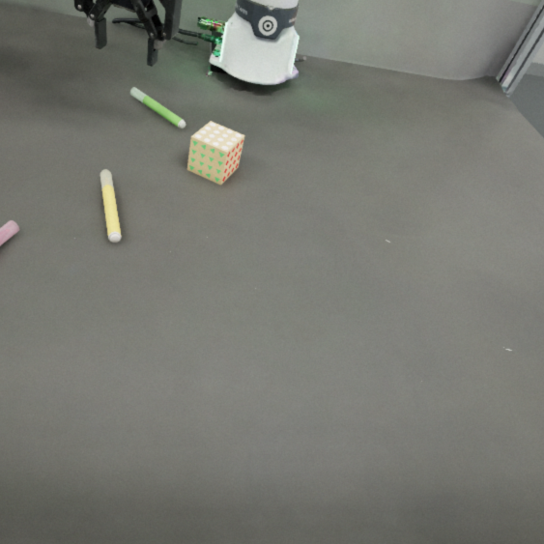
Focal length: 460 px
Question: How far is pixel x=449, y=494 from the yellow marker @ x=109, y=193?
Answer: The actual distance between pixel x=449, y=494 and the yellow marker @ x=109, y=193 is close to 50.8 cm.

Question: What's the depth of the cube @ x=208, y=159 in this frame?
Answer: The depth of the cube @ x=208, y=159 is 66.3 cm.

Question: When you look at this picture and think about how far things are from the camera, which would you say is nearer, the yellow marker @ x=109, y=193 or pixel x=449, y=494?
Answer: The yellow marker @ x=109, y=193 and pixel x=449, y=494 differ in depth, and the closer of them is pixel x=449, y=494.

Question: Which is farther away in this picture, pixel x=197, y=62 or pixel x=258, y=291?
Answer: Of pixel x=197, y=62 and pixel x=258, y=291, the one sitting further away is pixel x=197, y=62.

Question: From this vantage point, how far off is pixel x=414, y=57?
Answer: The distance between the camera and pixel x=414, y=57 comes out to 117.2 cm.

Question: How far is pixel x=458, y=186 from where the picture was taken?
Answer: The depth of pixel x=458, y=186 is 83.6 cm.

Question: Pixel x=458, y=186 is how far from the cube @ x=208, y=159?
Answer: The direct distance between the cube @ x=208, y=159 and pixel x=458, y=186 works out to 46.1 cm.

